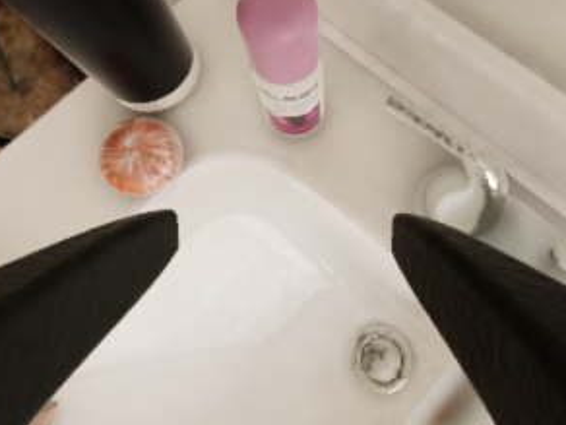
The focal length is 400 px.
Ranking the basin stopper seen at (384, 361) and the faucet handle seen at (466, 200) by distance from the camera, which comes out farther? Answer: The basin stopper
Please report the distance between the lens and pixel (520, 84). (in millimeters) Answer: 191 mm
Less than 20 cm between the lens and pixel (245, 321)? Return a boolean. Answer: False
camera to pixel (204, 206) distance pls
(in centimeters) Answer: 30.3 cm
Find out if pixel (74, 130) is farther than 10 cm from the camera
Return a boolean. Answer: True
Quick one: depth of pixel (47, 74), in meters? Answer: 1.308 m
